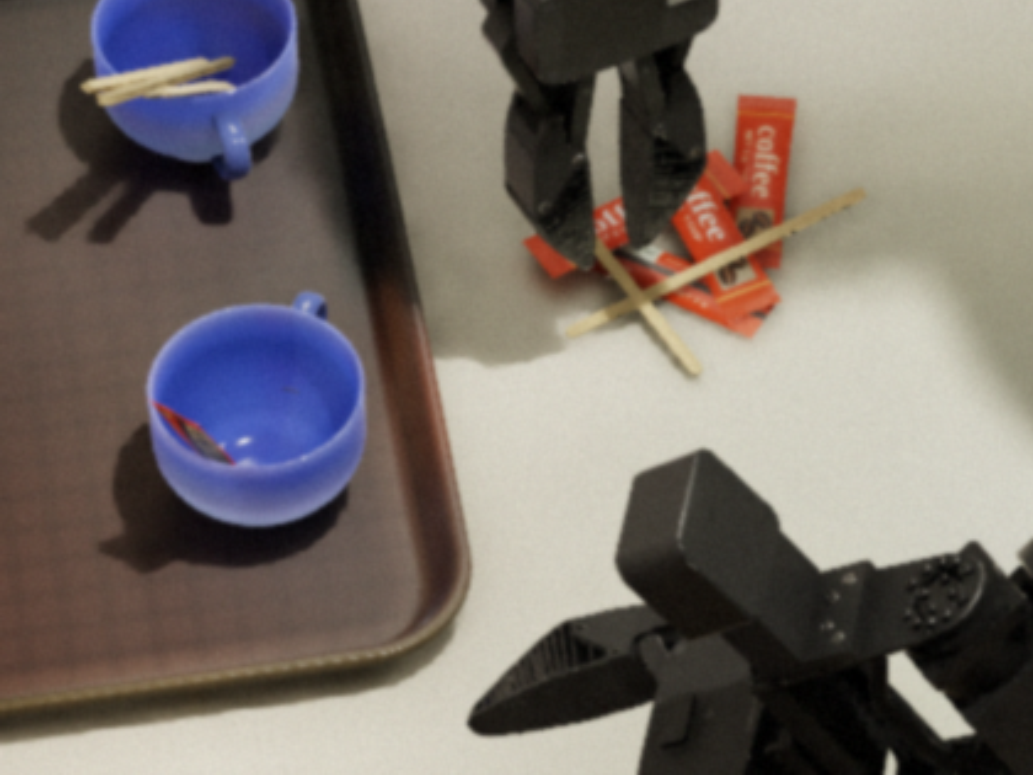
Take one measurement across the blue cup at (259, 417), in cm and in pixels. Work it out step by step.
Physical size ≈ 9.2 cm
Opposite edges: (237, 307), (281, 523)
Apparent size = sqrt((281 - 237)^2 + (523 - 307)^2) = 220 px
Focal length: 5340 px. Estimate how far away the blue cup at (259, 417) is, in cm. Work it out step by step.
Depth = focal length * physical size / apparent size = 5340 * 9.2 / 220 = 223.3 cm
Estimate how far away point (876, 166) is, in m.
2.280
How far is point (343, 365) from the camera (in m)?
2.132
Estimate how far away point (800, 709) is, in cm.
178.3
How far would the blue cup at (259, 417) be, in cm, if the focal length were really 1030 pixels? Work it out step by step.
Depth = focal length * physical size / apparent size = 1030 * 9.2 / 220 = 43.1 cm
